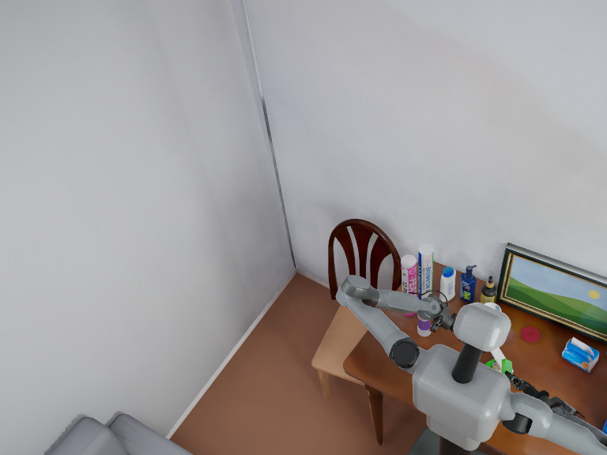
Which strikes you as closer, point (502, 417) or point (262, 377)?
point (502, 417)

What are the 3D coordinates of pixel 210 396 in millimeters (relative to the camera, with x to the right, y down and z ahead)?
(-552, 1002, 3943)

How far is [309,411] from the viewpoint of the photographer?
378.4 centimetres

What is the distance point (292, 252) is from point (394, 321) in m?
1.268

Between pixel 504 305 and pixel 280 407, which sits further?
pixel 280 407

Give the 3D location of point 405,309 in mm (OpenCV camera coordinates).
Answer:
(408, 326, 2649)

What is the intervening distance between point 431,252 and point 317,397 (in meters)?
1.317

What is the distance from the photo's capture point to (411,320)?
126.26 inches

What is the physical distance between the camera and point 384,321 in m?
2.484

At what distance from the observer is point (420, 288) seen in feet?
10.400

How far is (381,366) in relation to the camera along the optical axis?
3.057m

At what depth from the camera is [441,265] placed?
11.191ft

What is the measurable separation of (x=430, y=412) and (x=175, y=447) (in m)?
1.331

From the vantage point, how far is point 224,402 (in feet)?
12.796

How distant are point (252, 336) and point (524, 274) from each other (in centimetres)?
181.7

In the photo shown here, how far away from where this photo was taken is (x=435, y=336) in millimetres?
3126
